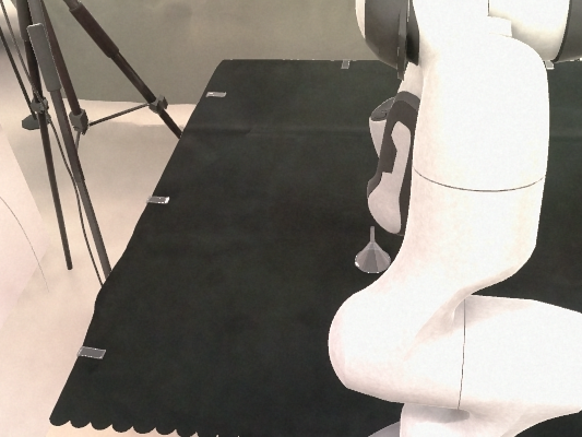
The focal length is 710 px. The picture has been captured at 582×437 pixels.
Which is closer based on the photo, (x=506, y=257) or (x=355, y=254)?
(x=506, y=257)

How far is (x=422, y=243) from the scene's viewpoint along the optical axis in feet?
2.00

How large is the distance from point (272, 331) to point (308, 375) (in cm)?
11.1

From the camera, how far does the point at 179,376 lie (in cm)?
114.9

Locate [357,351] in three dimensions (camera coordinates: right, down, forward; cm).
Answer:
(6.2, 12.4, 66.1)

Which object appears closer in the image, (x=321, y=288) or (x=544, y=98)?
(x=544, y=98)

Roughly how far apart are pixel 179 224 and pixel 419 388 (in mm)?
862

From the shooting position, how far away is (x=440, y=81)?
0.55 m

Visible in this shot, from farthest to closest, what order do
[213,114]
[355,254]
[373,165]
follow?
[213,114], [373,165], [355,254]

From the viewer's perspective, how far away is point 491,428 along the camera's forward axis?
0.68m

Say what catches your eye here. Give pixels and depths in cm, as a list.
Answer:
- clear funnel (367,260): 128.5 cm

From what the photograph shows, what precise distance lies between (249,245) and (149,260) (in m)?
0.20

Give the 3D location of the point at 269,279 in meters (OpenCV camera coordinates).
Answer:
(-0.040, 0.111, 1.295)

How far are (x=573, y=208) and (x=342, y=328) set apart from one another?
86.3 cm

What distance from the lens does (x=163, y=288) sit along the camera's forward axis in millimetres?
1299

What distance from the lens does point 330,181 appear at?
1492 millimetres

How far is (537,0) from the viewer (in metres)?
0.57

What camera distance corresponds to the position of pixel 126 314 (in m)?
1.26
